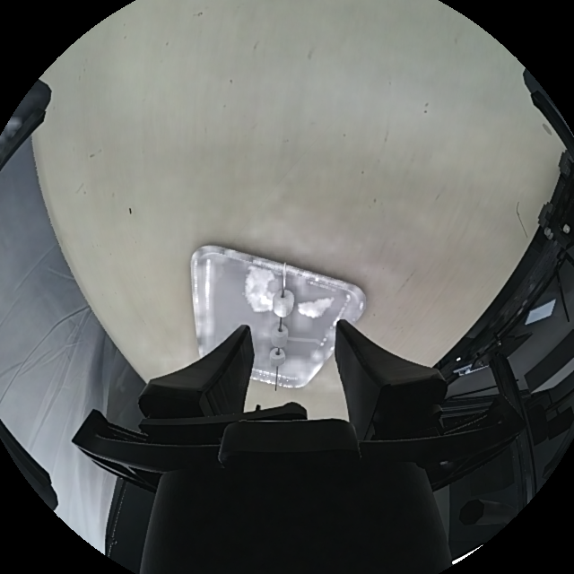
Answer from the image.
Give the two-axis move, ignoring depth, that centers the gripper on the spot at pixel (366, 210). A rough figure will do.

right 6 cm and up 7 cm

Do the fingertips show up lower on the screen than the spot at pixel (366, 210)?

yep

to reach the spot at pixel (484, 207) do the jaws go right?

yep

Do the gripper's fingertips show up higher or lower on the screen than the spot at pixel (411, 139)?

lower

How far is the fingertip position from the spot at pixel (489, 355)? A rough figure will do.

41 cm

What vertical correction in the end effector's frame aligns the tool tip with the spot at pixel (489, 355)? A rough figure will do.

down 15 cm

